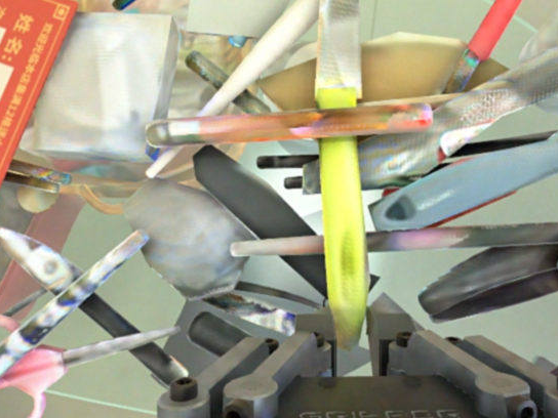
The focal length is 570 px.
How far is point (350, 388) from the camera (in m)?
0.130
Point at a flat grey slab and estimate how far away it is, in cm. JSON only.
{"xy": [190, 265], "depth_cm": 24.1}
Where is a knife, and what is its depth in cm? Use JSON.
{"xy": [339, 211], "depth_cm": 22.8}
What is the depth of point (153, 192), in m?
0.252
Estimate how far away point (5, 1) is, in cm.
24.8
